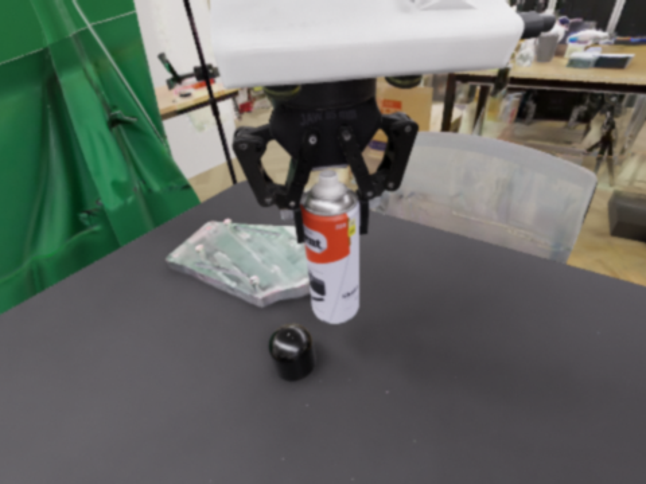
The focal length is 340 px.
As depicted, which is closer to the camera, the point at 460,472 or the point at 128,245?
the point at 460,472

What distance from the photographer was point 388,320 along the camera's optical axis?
461mm

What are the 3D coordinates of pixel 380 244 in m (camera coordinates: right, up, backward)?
(0.103, -0.003, -0.600)

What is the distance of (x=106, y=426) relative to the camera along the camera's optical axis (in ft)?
1.25

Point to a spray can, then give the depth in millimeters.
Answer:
(334, 268), 312 millimeters

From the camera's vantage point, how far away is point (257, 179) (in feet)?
0.86

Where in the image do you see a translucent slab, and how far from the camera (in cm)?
(280, 266), 54.2 cm

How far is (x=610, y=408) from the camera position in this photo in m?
0.34

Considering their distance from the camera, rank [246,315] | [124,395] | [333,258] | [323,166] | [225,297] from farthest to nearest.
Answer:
[225,297]
[246,315]
[124,395]
[333,258]
[323,166]

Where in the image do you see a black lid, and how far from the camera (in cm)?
[285,344], 38.3 cm

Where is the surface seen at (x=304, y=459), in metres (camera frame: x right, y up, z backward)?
(-0.017, -0.213, -0.334)

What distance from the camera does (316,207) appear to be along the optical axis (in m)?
0.28

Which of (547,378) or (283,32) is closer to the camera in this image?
(283,32)

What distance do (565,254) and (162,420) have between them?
2.384 feet

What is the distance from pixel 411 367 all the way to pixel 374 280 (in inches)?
6.17

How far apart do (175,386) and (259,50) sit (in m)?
0.40

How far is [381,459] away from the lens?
0.33m

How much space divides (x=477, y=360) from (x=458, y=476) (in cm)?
13.2

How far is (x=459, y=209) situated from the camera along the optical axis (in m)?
0.81

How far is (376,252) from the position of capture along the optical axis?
0.58 metres
